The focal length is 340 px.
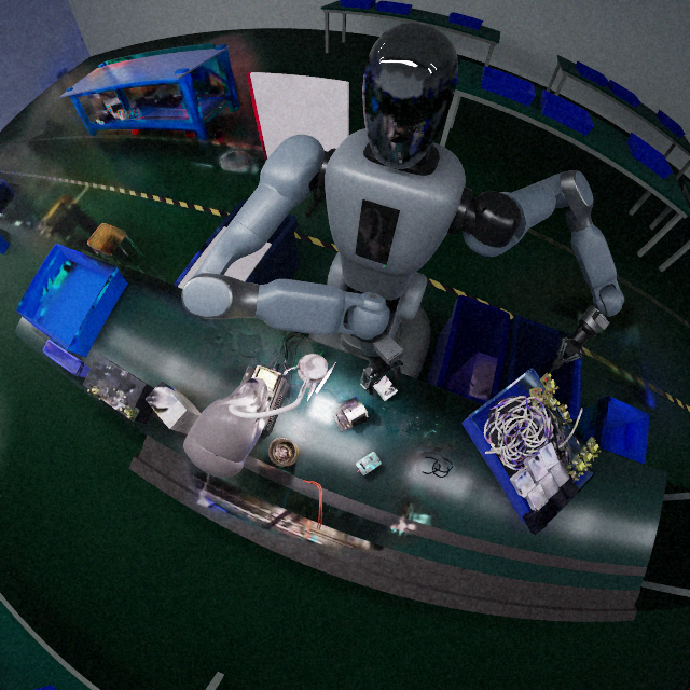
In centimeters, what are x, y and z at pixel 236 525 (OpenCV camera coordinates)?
(-30.1, 50.2, 81.1)

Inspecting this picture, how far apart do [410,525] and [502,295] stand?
1602 millimetres

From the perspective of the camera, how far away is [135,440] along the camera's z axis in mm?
1585

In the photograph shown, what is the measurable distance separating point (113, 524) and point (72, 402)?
2.673 ft

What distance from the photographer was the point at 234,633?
1.225 metres

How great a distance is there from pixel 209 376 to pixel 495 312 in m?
1.244

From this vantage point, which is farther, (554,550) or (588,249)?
(554,550)

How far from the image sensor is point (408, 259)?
656mm

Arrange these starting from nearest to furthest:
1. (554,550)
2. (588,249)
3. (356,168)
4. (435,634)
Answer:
(356,168) → (588,249) → (554,550) → (435,634)

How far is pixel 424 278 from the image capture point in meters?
0.915

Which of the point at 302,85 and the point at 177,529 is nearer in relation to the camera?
the point at 302,85

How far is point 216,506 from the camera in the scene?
2.746 ft

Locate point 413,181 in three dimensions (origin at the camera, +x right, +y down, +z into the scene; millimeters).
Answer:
(118, -281, 525)

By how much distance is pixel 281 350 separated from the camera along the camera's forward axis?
1032 mm

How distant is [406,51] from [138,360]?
1.139 metres

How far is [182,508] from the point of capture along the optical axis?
1470mm

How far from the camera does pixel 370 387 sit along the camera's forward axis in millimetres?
903

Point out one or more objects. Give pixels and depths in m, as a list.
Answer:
- blue crate [79,305]: 1.081 m
- white carton [177,412]: 0.806 m
- box [473,376]: 1.345 m
- solder spool [354,412]: 0.906 m
- large grey rounded equipment [230,419]: 0.685 m
